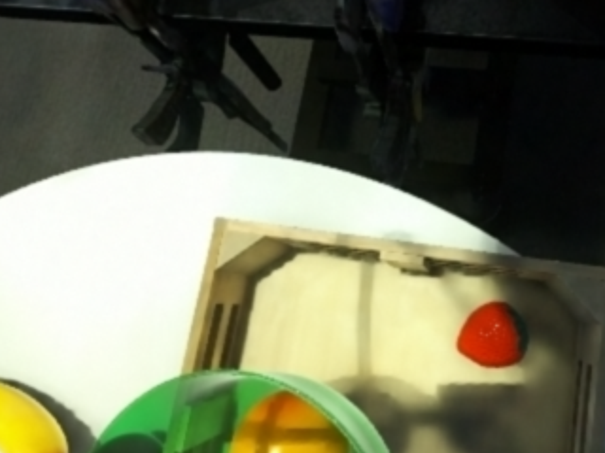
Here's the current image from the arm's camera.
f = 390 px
Let me know the depth of the surface at column 2, row 410.
=> about 378 mm
Between the surface at column 511, row 404 and the surface at column 518, row 97, which is further from where the shot was taken?
=> the surface at column 518, row 97
Estimate depth: the surface at column 150, row 314.
=> about 386 mm
